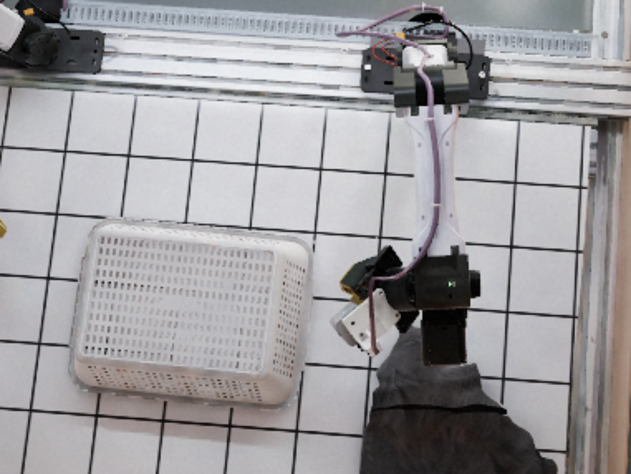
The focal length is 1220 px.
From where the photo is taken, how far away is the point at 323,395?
1.81 meters

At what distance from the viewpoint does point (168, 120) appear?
1.92 metres

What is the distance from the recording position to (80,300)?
6.145 ft

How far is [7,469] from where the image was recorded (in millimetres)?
1833

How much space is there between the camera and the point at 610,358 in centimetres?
183.4

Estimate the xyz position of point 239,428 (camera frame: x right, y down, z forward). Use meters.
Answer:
(-0.112, 0.283, 1.814)

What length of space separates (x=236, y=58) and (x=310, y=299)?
402 millimetres

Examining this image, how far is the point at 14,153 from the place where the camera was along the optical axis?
1933mm

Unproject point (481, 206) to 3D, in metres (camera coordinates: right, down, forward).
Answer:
(0.253, -0.047, 1.850)

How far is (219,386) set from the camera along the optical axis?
1775 millimetres

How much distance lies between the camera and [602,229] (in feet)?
6.15

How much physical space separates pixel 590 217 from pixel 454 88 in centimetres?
54.3

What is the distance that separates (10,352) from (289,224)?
1.507 feet

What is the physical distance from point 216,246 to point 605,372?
0.62 meters

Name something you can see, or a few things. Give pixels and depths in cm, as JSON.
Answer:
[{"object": "white plastic basket", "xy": [265, 393], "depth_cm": 177.3}]
